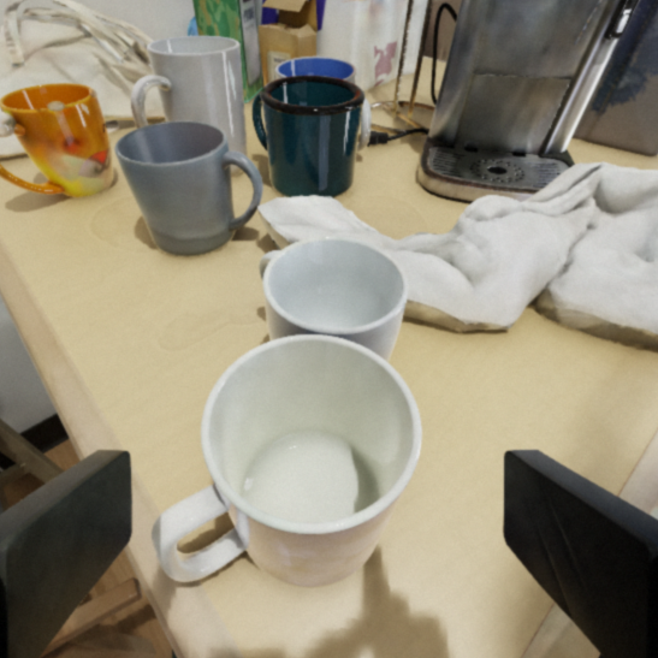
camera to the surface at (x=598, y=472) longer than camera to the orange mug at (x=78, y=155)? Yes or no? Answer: No.
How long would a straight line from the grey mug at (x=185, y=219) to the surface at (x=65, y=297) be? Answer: 11.7 centimeters.
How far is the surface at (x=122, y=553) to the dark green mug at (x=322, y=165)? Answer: 94.1 centimeters.
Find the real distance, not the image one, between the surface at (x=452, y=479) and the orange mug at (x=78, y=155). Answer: 44.0 centimeters.
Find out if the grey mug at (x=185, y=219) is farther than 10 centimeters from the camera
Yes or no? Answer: Yes.
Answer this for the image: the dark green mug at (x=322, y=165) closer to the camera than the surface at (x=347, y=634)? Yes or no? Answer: No.
